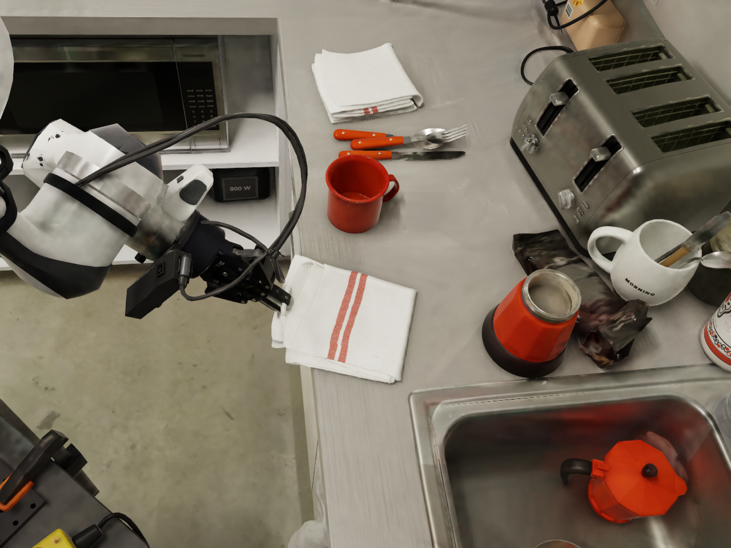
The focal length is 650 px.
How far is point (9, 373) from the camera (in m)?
1.749
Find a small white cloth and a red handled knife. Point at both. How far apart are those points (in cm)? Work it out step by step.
Small white cloth: pixel (358, 82), depth ≈ 110.6 cm
Red handled knife: pixel (441, 156), depth ≈ 106.7 cm
Offset across the image ≈ 19.0 cm
Depth offset = 110.6 − 106.7 = 3.9 cm
Straight-line distance = √(offset across the image² + depth offset²) = √(19.0² + 3.9²) = 19.4 cm
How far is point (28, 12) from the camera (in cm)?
117.1
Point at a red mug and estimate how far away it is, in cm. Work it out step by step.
Location: (357, 198)
Opposite edges: (332, 224), (376, 159)
Span in pixels = √((376 − 332)² + (224 − 159)²) = 78 px
Physical span ≈ 11.4 cm
Depth = focal length × physical span / span in pixels = 650 × 11.4 / 78 = 95.0 cm
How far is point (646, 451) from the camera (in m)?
0.904
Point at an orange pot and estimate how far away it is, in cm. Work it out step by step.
Location: (505, 325)
Opposite edges: (492, 308), (565, 353)
Span in pixels = √((565 − 492)² + (353 − 308)²) = 86 px
Physical span ≈ 11.2 cm
Depth = focal length × physical span / span in pixels = 650 × 11.2 / 86 = 84.7 cm
